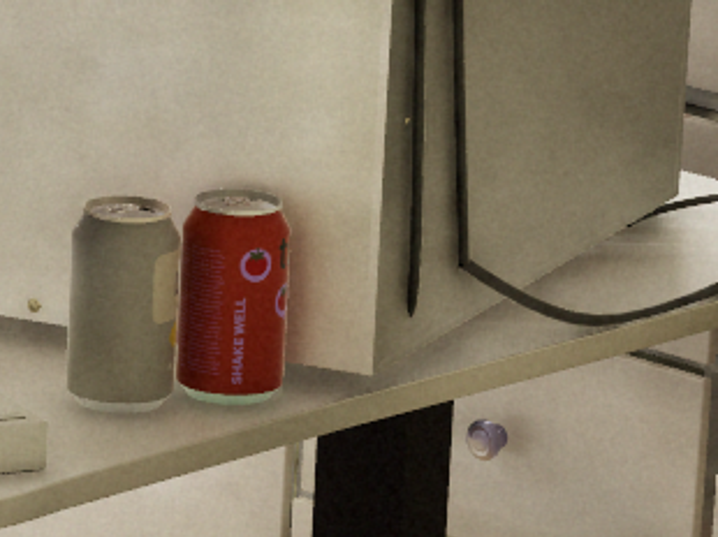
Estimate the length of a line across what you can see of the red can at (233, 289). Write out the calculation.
Real span ≈ 13.3 cm
Edges: (228, 404), (238, 189)
Span in pixels = √((238 − 228)² + (404 − 189)²) = 215 px
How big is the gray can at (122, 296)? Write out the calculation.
Real span ≈ 13.2 cm
Edges: (118, 411), (127, 197)
Span in pixels = √((127 − 118)² + (411 − 197)²) = 214 px
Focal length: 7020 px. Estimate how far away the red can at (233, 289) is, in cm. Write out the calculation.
Distance from the camera = focal length × real span ÷ span in pixels = 7020 × 13.3 ÷ 215 = 434.3 cm
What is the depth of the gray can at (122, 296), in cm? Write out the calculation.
Distance from the camera = focal length × real span ÷ span in pixels = 7020 × 13.2 ÷ 214 = 433.0 cm
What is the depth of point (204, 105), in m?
4.30
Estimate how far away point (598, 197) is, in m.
4.60
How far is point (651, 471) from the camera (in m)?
5.41
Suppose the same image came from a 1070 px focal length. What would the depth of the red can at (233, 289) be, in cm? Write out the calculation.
Distance from the camera = focal length × real span ÷ span in pixels = 1070 × 13.3 ÷ 215 = 66.2 cm
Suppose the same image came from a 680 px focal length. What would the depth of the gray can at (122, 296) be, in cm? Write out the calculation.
Distance from the camera = focal length × real span ÷ span in pixels = 680 × 13.2 ÷ 214 = 41.9 cm
